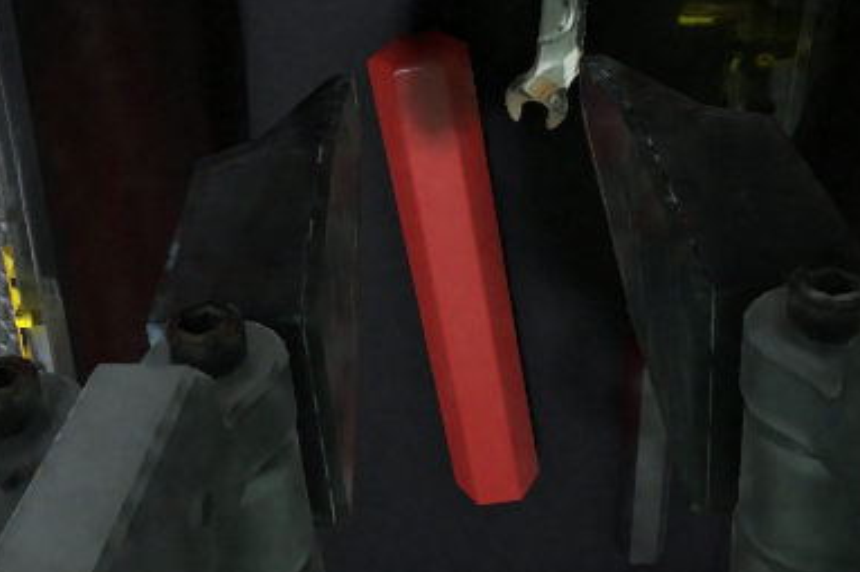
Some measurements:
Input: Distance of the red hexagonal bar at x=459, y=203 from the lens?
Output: About 0.296 m
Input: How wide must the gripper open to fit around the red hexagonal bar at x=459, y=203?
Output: About 0.024 m
